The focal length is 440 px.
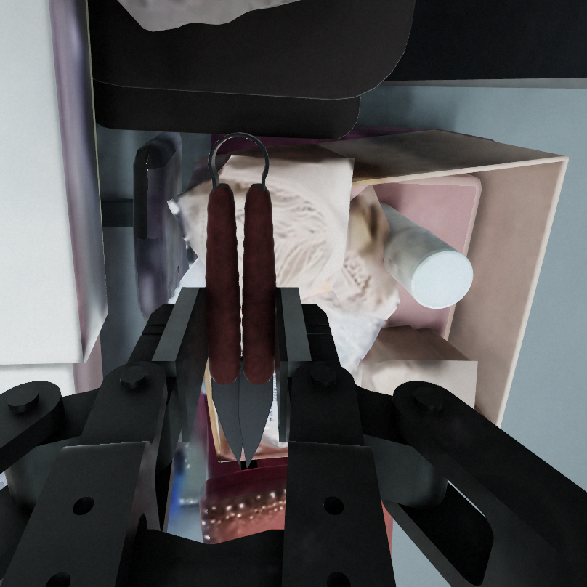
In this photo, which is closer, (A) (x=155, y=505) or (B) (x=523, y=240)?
(A) (x=155, y=505)

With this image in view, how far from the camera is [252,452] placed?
0.146 meters

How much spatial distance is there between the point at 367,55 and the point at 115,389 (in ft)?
1.147

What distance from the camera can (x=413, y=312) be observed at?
0.669 meters

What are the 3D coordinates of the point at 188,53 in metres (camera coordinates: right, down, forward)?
(-0.083, -0.189, 0.317)

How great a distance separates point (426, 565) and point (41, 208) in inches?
69.87

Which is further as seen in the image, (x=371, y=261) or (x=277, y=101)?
(x=371, y=261)

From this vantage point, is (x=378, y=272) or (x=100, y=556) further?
(x=378, y=272)

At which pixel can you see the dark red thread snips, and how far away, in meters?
[253, 375], 0.131 meters

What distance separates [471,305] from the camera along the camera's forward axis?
0.670 metres

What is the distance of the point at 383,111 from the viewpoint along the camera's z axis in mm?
890

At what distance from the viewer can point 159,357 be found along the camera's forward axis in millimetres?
94

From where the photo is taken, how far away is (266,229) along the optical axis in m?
0.116

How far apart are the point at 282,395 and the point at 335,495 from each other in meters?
0.039

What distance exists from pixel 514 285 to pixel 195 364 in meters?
0.553

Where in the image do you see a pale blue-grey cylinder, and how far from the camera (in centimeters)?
(442, 282), 43.2 centimeters

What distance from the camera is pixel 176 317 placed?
0.108m

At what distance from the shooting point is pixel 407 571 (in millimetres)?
1581

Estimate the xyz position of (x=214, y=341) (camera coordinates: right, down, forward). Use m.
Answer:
(-0.023, 0.013, 0.127)
